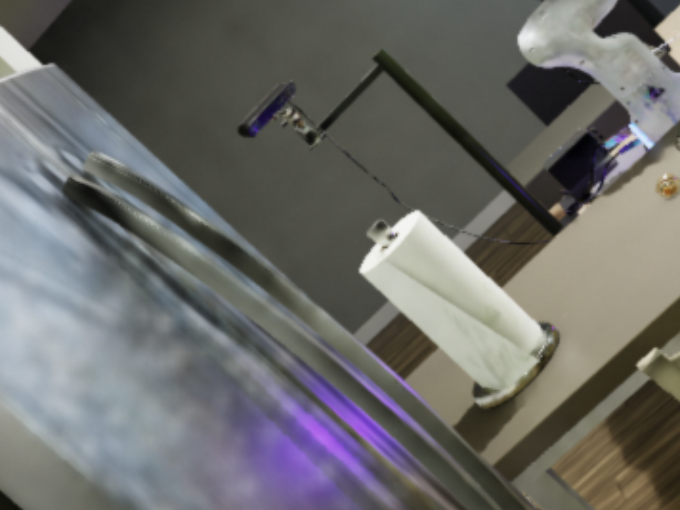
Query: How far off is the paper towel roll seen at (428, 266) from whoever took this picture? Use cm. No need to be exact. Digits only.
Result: 196
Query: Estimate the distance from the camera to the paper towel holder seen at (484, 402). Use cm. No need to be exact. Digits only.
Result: 203
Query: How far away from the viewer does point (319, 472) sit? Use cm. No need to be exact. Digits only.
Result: 116
